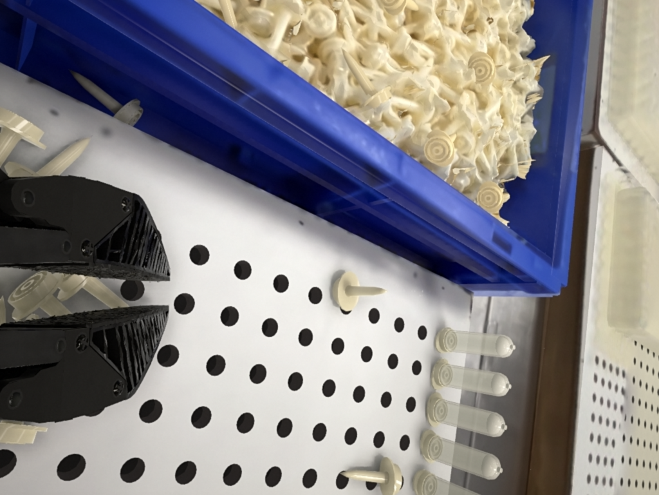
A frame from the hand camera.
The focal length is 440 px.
closer: the standing capped tube seen at [434, 413] or the cream spike cap seen at [25, 302] ... the cream spike cap
depth of the surface at [43, 215] ... 107 mm
range to the surface at [97, 143] ... 193 mm
camera depth of the surface at [61, 216] ... 114 mm
the surface at [229, 319] vs the surface at [111, 351] closest ... the surface at [111, 351]
